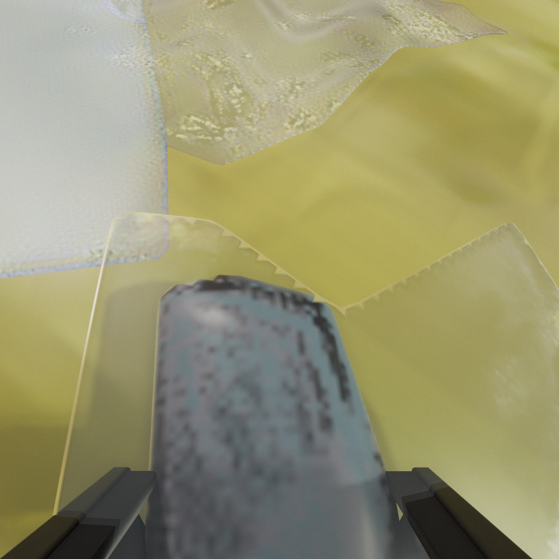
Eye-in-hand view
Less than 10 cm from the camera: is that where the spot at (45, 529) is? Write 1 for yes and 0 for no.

1

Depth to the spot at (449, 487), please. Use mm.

I'd estimate 81 mm.

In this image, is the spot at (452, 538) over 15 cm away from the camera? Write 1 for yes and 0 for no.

0

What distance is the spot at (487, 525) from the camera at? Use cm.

6.7 cm, roughly.

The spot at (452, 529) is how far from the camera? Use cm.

Its depth is about 6.7 cm.

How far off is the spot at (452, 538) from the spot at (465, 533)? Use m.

It's about 0.003 m.

